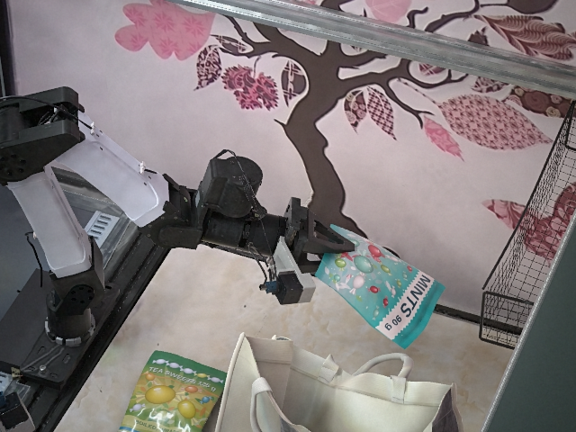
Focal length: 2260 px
[request] What's the depth to the surface at (220, 113)? Roughly is fine. Tell me briefly.
[reply] Looks like 11ft.
[request] Is the surface at (184, 249) less than 4ft away from where the picture was taken?
[reply] no
[request] camera to the teal candy bag located at (410, 304) distance pls
Roughly is fine. Tell me briefly.
[reply] Maybe 10ft.
[request] Depth reading at the surface at (36, 121)? Roughly is fine. Tell me briefly.
[reply] 10ft, roughly.
[request] What's the z-distance of the surface at (220, 274) from the camera? Roughly is fine. Tell me briefly.
[reply] Close to 11ft.
[request] What's the depth to the surface at (482, 3)? Roughly is fine. Tell me briefly.
[reply] Estimated at 10ft.
[request] Depth reading at the surface at (471, 343)? Roughly is fine. Tell me briefly.
[reply] Estimated at 10ft.
[request] The surface at (197, 429) — depth? Roughly is fine. Tell me briefly.
[reply] Maybe 10ft.
